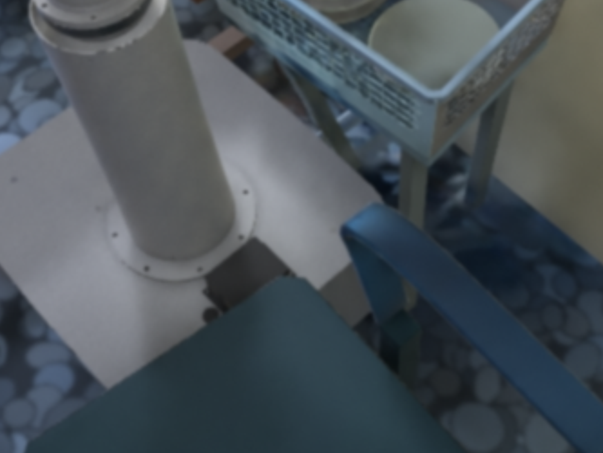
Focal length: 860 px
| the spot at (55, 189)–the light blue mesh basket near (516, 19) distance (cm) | 82.6 |
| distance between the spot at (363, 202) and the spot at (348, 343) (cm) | 33.8 |
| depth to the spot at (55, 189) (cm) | 151.1 |
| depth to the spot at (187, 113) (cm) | 116.1 |
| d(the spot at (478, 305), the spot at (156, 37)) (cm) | 48.5 |
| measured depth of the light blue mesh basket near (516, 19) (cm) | 115.7 |
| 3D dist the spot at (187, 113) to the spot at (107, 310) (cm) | 39.6 |
